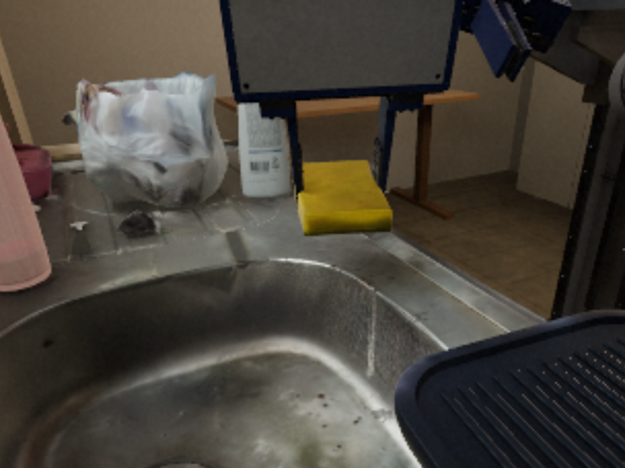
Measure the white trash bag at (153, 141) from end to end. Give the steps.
Physical size ~ 17.5 cm
Edge pixels: (80, 148), (219, 136)
Size in pixels = sqrt((219 - 80)**2 + (148 - 136)**2) = 140 px
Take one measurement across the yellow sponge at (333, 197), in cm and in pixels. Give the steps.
Physical size ~ 6.9 cm
Edge pixels: (298, 199), (384, 195)
Size in pixels = sqrt((384 - 298)**2 + (199 - 195)**2) = 86 px
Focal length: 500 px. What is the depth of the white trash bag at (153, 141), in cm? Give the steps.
Distance from the camera = focal length * physical size / size in pixels = 500 * 17.5 / 140 = 62.5 cm
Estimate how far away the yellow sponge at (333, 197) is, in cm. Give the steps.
Distance from the camera = focal length * physical size / size in pixels = 500 * 6.9 / 86 = 40.1 cm
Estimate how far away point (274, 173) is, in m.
0.69
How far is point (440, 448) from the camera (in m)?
0.24
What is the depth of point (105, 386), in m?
0.49
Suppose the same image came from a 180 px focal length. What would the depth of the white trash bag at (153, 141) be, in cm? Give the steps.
Distance from the camera = focal length * physical size / size in pixels = 180 * 17.5 / 140 = 22.5 cm
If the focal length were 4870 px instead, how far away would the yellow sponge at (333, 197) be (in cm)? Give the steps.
Distance from the camera = focal length * physical size / size in pixels = 4870 * 6.9 / 86 = 390.7 cm
